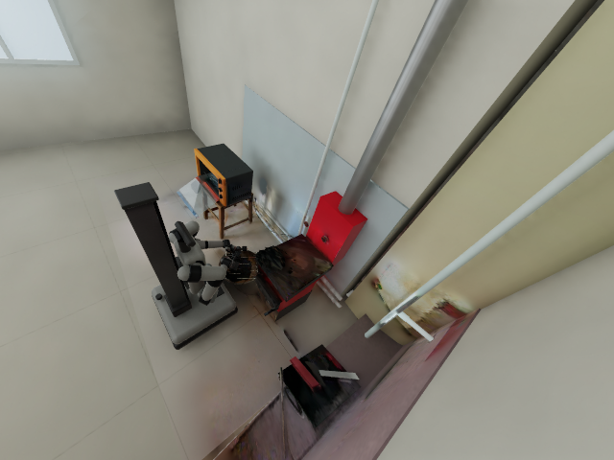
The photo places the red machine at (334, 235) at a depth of 1.5 meters.
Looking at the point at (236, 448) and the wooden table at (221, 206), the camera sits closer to the point at (236, 448).
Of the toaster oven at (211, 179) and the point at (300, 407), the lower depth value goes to the point at (300, 407).
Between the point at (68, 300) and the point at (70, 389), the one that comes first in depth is the point at (70, 389).
